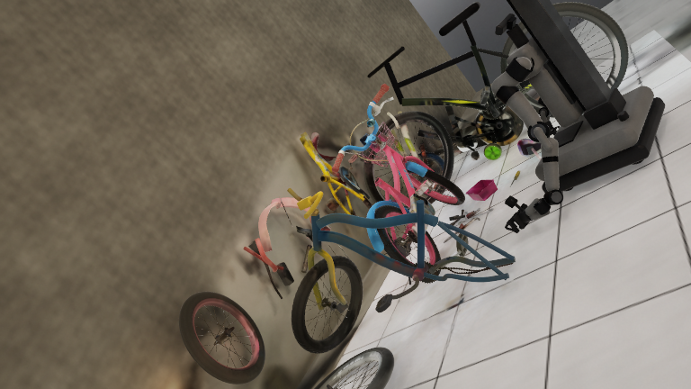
In this image, the depth of the pink plastic tray at (484, 194) is roughly 3.33 m.
The estimated distance from the mudguard at (264, 234) to point (552, 38) is 1.65 m.
The depth of the mudguard at (264, 234) is 2.97 m.
The front-to-back separation from the wheel at (381, 354) back to the dark bike at (433, 102) is 1.26 m.
Point (415, 209) lies at roughly 2.98 m from the camera.
